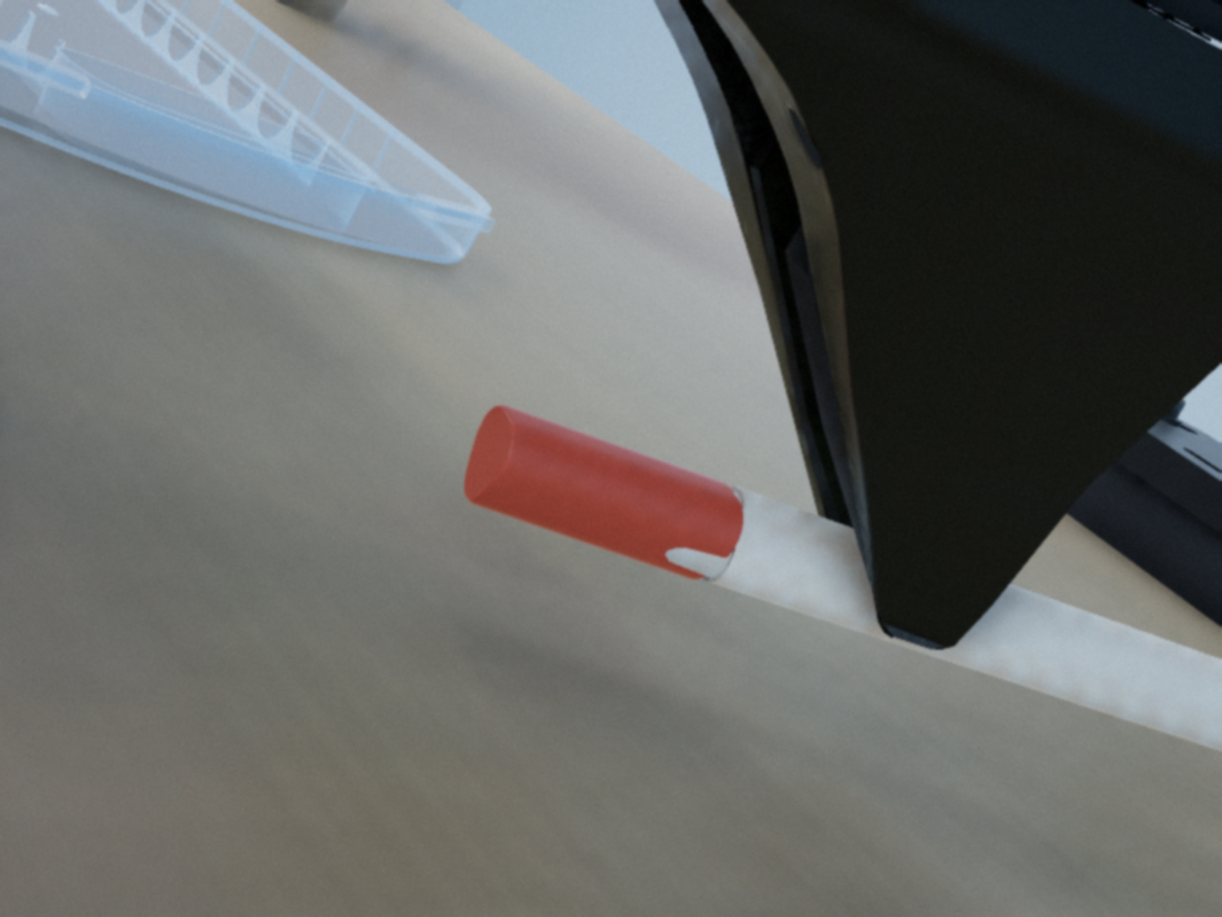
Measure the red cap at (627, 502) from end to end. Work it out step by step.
True span ≈ 3.4 cm
Edge pixels: (472, 449), (738, 540)
Apparent span = sqrt((738 - 472)^2 + (540 - 449)^2) = 281 px
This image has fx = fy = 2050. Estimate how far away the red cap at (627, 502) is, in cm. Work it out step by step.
Distance from the camera = focal length * true span / apparent span = 2050 * 3.4 / 281 = 24.8 cm
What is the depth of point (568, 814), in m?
0.20
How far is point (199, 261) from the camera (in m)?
0.32
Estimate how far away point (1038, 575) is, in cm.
42.2
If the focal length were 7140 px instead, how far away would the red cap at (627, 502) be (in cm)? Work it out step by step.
Distance from the camera = focal length * true span / apparent span = 7140 * 3.4 / 281 = 86.4 cm
